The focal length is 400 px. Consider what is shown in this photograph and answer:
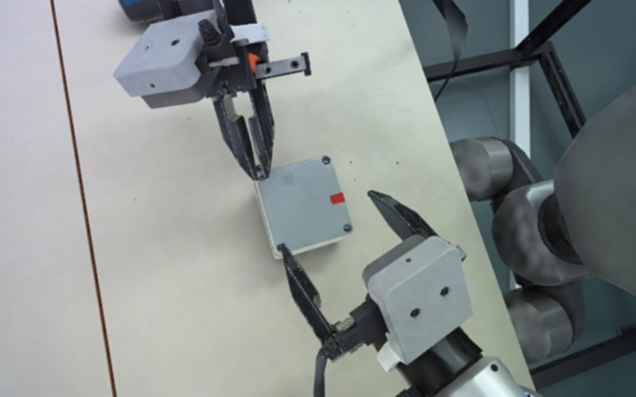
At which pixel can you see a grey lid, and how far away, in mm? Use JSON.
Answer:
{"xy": [291, 211], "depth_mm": 363}

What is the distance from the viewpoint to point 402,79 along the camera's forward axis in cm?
47.9

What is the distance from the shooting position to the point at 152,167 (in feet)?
1.366

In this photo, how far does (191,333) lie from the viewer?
38.4 cm

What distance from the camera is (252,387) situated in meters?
0.381

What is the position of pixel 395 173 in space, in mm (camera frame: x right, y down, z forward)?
(87, -29, 450)

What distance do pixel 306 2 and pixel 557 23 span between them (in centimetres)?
98.1

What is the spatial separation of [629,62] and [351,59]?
1585 mm

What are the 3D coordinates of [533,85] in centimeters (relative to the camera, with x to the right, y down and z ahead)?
(77.3, -40.5, 143.4)

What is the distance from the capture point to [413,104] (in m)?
0.473

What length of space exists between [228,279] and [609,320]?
1.371m

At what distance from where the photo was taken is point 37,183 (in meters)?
0.398

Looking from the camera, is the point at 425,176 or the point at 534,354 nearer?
the point at 425,176

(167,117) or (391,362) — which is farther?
(167,117)

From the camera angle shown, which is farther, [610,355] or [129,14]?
[610,355]

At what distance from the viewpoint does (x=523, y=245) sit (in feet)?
1.684

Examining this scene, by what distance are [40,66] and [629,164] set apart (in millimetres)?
565

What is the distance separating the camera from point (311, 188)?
0.370m
